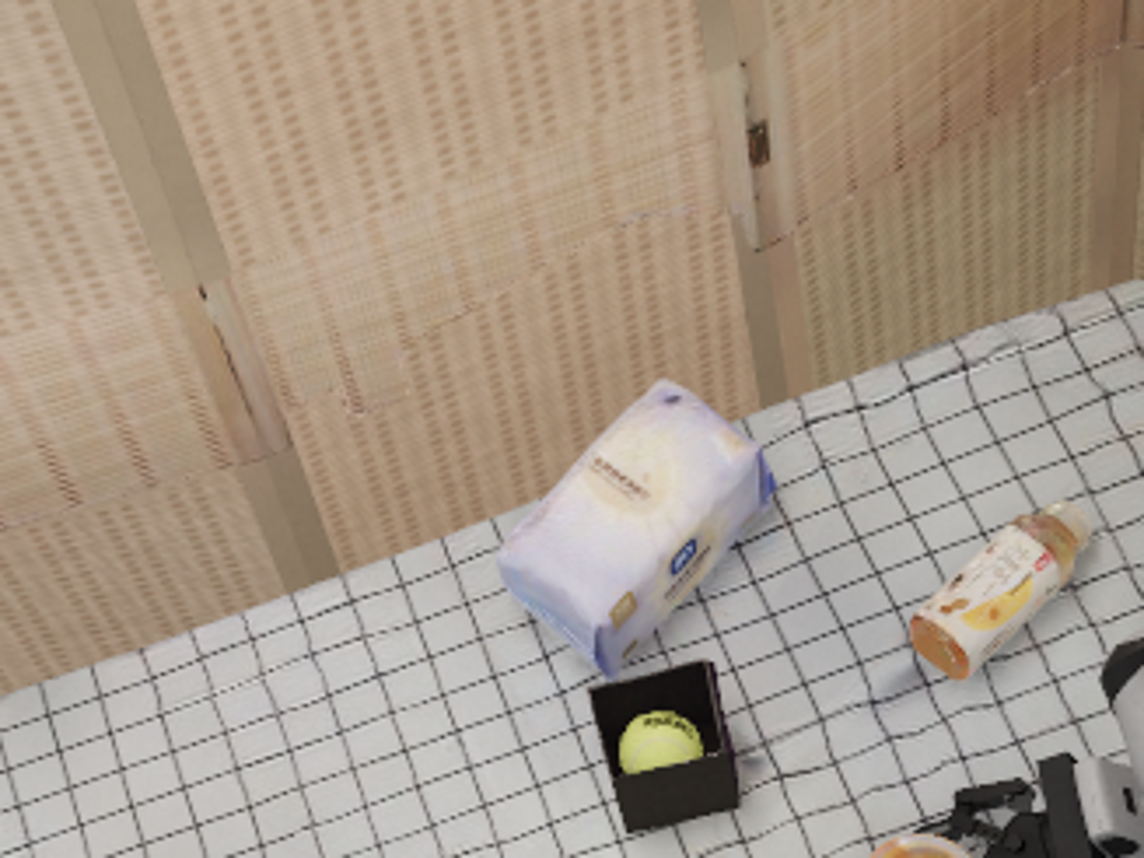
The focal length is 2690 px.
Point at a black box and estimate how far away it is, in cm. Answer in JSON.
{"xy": [687, 681], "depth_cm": 220.0}
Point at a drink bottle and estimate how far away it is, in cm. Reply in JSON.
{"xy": [1012, 562], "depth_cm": 221.1}
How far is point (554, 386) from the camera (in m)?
2.69
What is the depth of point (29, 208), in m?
2.24
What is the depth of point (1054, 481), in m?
2.30
